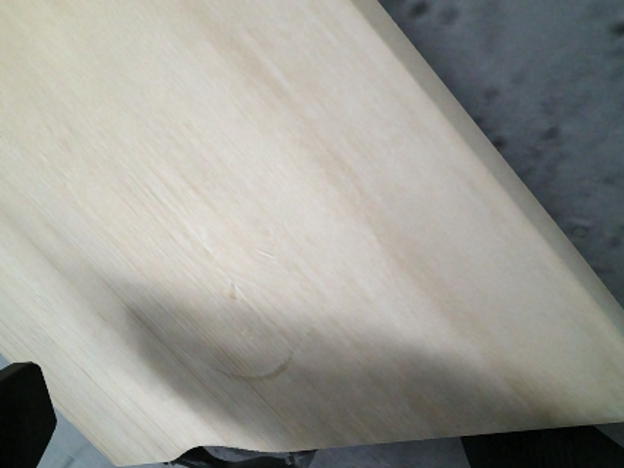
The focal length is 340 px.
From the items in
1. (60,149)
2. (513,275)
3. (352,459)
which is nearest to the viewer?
(513,275)

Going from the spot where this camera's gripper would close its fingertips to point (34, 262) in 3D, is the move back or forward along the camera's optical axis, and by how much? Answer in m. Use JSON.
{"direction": "forward", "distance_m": 0.030}

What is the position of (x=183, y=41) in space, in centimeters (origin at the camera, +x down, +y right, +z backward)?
(-2.9, -1.9, -5.0)

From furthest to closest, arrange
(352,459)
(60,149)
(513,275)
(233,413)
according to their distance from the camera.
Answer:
(352,459) > (233,413) > (60,149) > (513,275)

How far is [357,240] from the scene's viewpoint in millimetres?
55

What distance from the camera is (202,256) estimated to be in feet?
0.241

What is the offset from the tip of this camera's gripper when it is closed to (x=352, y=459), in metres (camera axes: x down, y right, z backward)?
(0.044, 0.028, -0.044)

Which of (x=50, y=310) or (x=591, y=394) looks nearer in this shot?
(x=591, y=394)

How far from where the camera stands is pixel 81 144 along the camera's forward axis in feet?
0.235

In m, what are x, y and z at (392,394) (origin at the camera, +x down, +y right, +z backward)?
(0.032, 0.016, -0.070)

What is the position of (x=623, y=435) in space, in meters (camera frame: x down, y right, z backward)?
(0.042, 0.065, -0.077)

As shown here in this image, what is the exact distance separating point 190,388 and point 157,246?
2.20 inches

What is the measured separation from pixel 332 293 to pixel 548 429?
1.62 inches

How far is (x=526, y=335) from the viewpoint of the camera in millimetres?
52

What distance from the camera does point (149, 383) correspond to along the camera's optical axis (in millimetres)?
121

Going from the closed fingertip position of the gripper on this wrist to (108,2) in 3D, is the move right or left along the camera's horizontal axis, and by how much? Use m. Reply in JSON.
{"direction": "left", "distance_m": 0.019}

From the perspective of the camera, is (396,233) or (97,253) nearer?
(396,233)

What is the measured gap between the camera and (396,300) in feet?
0.191

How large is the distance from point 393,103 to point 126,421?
0.600 feet

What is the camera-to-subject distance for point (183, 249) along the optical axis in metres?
0.075

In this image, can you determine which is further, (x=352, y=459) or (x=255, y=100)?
(x=352, y=459)

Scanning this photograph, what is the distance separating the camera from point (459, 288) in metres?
0.052

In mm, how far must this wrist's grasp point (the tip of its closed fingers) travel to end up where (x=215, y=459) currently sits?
108

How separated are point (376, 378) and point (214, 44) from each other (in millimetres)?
66

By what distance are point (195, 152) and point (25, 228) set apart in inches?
3.28

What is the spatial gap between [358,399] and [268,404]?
0.098 feet

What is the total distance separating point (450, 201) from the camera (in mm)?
47
